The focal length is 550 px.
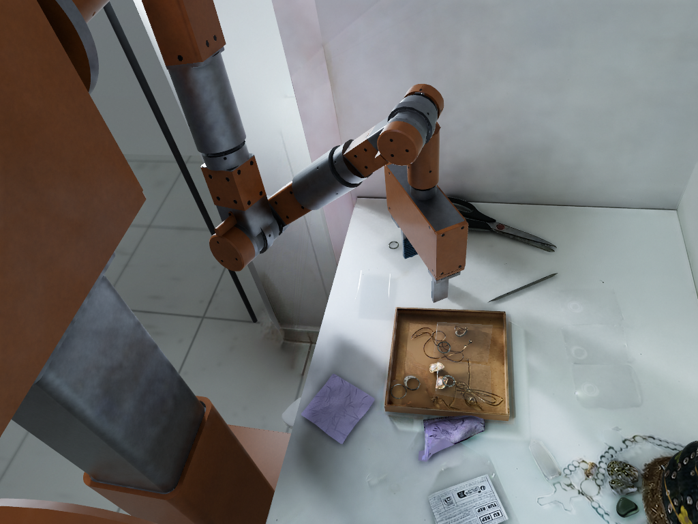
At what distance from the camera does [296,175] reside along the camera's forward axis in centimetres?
73.4

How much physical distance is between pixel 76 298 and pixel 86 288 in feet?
0.047

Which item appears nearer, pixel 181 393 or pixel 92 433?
pixel 92 433

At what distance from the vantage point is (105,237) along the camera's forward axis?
50.0 cm

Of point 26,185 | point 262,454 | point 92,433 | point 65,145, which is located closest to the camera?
point 26,185

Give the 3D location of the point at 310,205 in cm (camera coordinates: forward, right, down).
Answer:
(73.0, -5.1, -7.5)

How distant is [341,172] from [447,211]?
0.143 m

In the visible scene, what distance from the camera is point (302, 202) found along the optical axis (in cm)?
72.8

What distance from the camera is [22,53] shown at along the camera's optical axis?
1.306 ft

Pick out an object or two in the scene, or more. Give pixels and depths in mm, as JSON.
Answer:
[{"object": "small clear bag", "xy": [375, 301], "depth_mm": 858}, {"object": "black handled scissors", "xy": [474, 217], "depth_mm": 939}, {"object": "purple cloth", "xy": [338, 401], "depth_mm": 759}, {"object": "brown tray", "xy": [405, 325], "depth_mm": 827}]

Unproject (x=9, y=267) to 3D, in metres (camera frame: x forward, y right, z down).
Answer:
(0.399, -0.248, 0.004)

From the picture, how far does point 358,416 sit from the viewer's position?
0.740 m

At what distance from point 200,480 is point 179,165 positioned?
91.1 cm

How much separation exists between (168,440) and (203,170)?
34.9 centimetres

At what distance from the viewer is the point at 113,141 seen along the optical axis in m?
0.502

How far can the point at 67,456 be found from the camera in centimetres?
64.9

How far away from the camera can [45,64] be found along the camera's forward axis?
1.376ft

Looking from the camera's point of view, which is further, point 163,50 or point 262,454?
point 262,454
